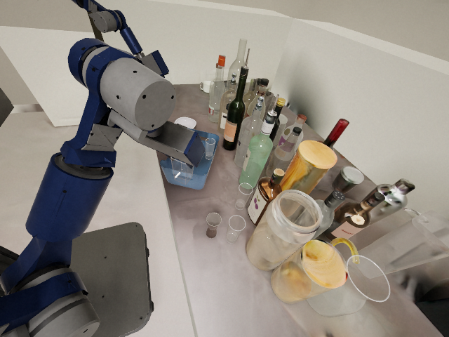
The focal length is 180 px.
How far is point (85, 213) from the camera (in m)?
0.21
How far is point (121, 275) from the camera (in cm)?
90.7
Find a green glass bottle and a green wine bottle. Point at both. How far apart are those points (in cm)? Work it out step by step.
Green glass bottle: pixel (257, 148), depth ~ 56.1 cm
Green wine bottle: pixel (233, 125), depth ~ 74.7 cm
Gap in the image plane ~ 13.3 cm
Depth gap = 74.7 - 56.1 = 18.6 cm
Total distance = sqrt(gap in the image plane**2 + depth gap**2) = sqrt(13.3**2 + 18.6**2) = 22.9 cm
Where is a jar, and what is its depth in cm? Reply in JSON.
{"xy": [297, 286], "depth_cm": 38.4}
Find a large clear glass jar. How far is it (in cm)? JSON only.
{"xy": [281, 232], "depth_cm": 36.2}
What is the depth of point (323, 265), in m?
0.35
